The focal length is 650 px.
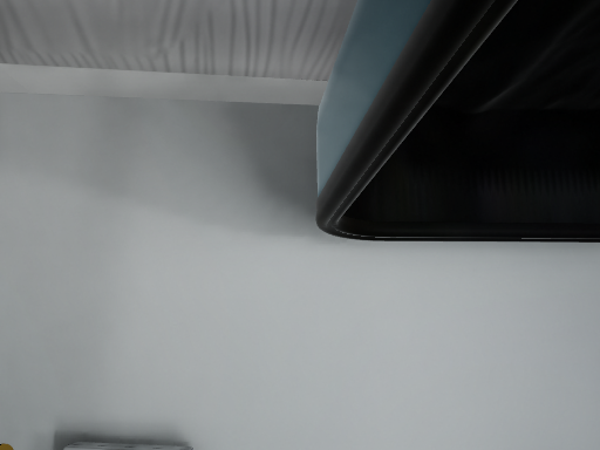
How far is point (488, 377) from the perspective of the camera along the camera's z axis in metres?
0.44

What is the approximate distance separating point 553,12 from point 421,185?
0.14m

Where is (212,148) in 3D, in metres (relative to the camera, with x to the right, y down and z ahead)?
(-0.062, -0.055, 0.462)

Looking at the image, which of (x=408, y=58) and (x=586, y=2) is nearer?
(x=408, y=58)

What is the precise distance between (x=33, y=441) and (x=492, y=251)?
13.07 inches

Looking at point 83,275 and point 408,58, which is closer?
point 408,58

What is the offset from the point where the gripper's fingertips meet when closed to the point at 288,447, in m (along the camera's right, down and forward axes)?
(-0.008, 0.110, 0.326)

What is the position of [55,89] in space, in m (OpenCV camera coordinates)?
(-0.200, -0.111, 0.529)

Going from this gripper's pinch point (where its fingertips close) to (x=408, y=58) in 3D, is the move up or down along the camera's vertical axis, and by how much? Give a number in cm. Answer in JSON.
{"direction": "up", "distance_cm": 8.3}

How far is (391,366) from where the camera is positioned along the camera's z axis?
43.9cm

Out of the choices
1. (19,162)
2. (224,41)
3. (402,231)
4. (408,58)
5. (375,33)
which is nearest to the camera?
(408,58)

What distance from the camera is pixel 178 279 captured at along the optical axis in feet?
1.44

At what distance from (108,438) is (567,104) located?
14.43 inches

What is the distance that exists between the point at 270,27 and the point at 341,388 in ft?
0.86

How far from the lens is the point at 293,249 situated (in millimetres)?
451

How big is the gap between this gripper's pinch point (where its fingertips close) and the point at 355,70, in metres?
0.20

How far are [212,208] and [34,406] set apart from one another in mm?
171

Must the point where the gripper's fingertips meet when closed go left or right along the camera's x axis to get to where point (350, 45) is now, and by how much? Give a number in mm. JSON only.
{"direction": "right", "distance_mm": 22}

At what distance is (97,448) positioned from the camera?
1.238 feet

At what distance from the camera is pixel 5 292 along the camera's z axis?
425 mm

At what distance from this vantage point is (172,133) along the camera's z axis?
1.514ft

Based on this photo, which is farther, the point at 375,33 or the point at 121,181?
the point at 121,181

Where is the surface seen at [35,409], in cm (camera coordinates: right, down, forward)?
(-16.7, 11.7, 41.0)

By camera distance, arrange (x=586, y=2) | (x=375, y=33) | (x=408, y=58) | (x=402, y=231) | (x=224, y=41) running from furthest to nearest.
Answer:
(x=224, y=41)
(x=402, y=231)
(x=586, y=2)
(x=375, y=33)
(x=408, y=58)

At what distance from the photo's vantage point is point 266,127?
0.47 meters

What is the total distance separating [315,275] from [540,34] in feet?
0.69

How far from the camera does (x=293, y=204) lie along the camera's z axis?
45.8 centimetres
